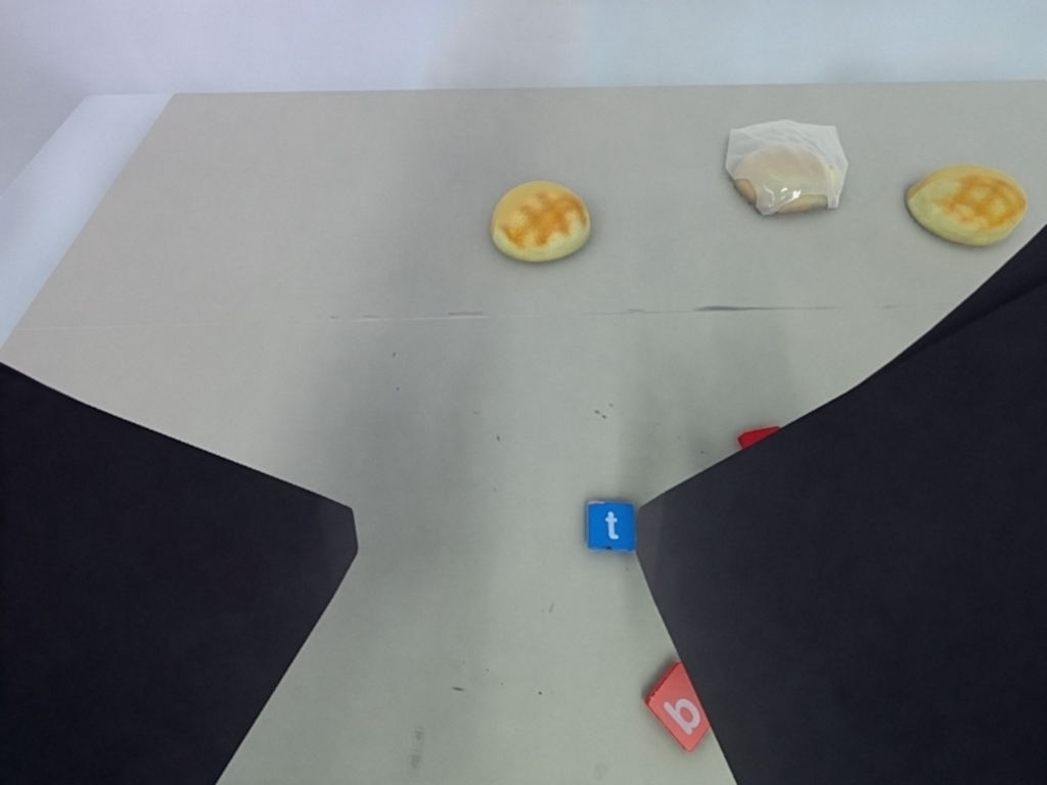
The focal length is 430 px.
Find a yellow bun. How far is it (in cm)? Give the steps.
Pixel: (948, 211)
Opposite edges: (966, 164), (966, 245)
Size in pixels = 245 - 164 = 81 px
Actual size: about 8.5 cm
Depth = focal length * actual size / size in pixels = 430 * 8.5 / 81 = 45.1 cm
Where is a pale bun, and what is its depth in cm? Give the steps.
Pixel: (768, 178)
Opposite edges: (730, 174), (846, 158)
Size in pixels = sqrt((846 - 730)^2 + (174 - 158)^2) = 117 px
Actual size: about 13.0 cm
Depth = focal length * actual size / size in pixels = 430 * 13.0 / 117 = 47.8 cm
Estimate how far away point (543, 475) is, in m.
0.32
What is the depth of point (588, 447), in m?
0.33
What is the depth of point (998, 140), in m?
0.52
